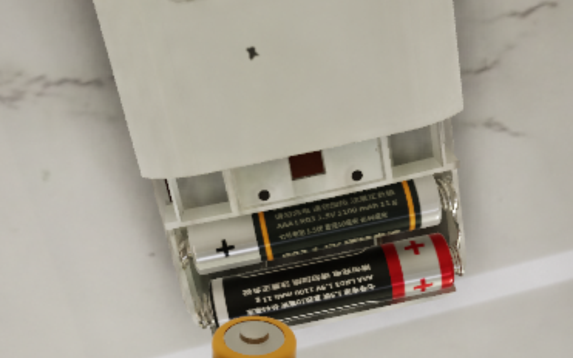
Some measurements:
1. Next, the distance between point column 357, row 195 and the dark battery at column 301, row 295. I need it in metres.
0.02 m
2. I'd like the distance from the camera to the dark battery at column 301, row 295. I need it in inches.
5 in
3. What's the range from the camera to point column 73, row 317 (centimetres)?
15 cm
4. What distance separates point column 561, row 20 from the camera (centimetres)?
14 cm
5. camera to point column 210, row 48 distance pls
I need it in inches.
4 in
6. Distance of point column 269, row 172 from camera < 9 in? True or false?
true
